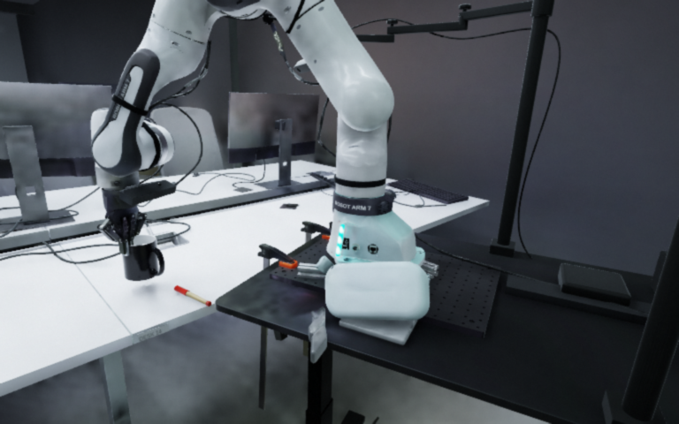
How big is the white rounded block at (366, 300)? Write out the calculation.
Physical size ≈ 18.2 cm
Edges: (325, 298), (429, 304)
Size in pixels = sqrt((429 - 325)^2 + (304 - 298)^2) = 104 px
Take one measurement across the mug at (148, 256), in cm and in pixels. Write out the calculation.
Physical size ≈ 10.1 cm
Edges: (123, 259), (162, 255)
Size in pixels = sqrt((162 - 123)^2 + (259 - 255)^2) = 39 px
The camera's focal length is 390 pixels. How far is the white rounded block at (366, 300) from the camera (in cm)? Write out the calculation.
Depth = focal length * physical size / size in pixels = 390 * 18.2 / 104 = 68.2 cm
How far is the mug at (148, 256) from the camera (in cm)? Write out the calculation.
Depth = focal length * physical size / size in pixels = 390 * 10.1 / 39 = 101.0 cm
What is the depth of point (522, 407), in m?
0.542
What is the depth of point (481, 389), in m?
0.567
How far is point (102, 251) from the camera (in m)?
1.277
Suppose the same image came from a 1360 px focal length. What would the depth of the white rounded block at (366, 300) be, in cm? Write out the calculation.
Depth = focal length * physical size / size in pixels = 1360 * 18.2 / 104 = 238.0 cm
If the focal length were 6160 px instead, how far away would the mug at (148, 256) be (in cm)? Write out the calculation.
Depth = focal length * physical size / size in pixels = 6160 * 10.1 / 39 = 1595.3 cm
